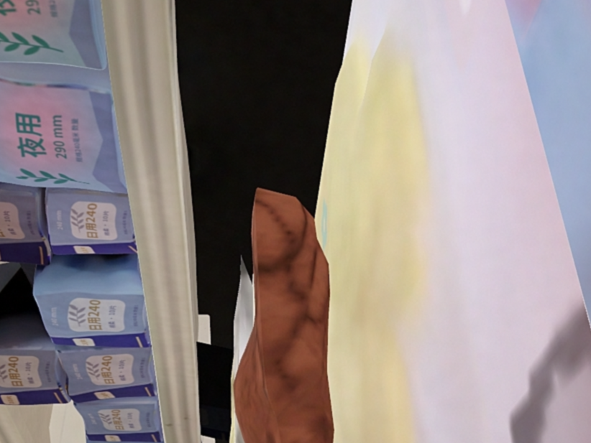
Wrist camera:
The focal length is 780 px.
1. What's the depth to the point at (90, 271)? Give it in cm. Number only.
84.8
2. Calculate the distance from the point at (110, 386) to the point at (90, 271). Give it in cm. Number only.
21.3
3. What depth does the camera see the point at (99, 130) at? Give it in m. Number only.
0.647
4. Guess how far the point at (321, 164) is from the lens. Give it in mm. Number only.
1257
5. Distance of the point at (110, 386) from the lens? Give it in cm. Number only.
99.4
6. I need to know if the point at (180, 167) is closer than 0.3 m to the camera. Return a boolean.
false
